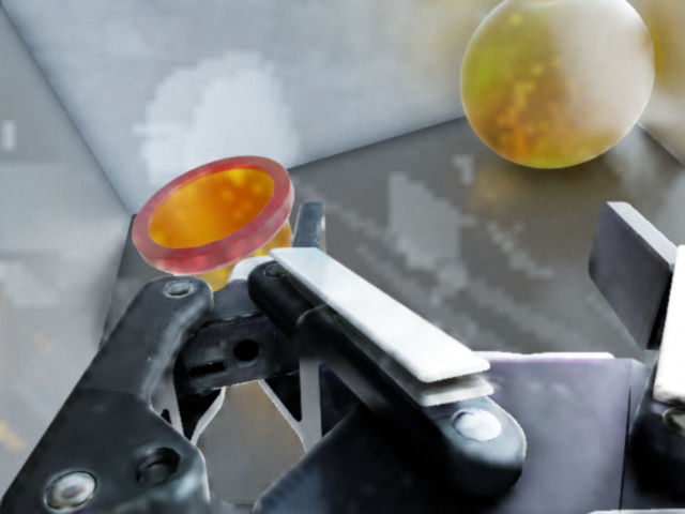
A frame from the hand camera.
From the look of it, the point at [34, 218] is 223 millimetres from the camera.
The round toy fruit at [536, 101] appears at a camera distance of 212 millimetres.
The point at [4, 182] is at a depth of 211 millimetres.
In this image, the depth of the point at [391, 81] is roughly 284 millimetres.
Along the camera's viewing axis, the point at [429, 512] is 71 millimetres out.
The point at [221, 77] is at a depth of 273 millimetres.
Between the point at [469, 126] and the point at [122, 338], the more distant from the lens is the point at [469, 126].
